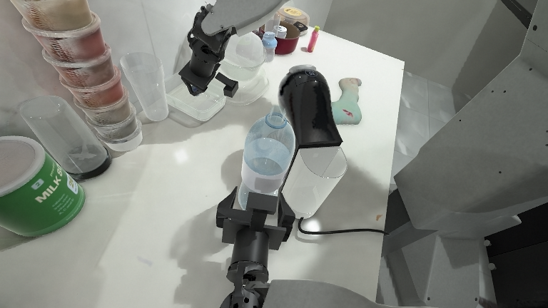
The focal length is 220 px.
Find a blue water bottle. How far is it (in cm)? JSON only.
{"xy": [265, 169], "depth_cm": 35.2}
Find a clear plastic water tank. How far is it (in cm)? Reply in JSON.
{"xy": [320, 172], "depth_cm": 49.8}
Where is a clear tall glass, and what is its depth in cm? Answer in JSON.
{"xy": [148, 65], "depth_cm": 56.9}
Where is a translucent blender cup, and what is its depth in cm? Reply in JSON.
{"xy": [75, 143], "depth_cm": 42.5}
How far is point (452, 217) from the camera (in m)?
0.527
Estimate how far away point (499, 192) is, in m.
0.411
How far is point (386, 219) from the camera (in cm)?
71.9
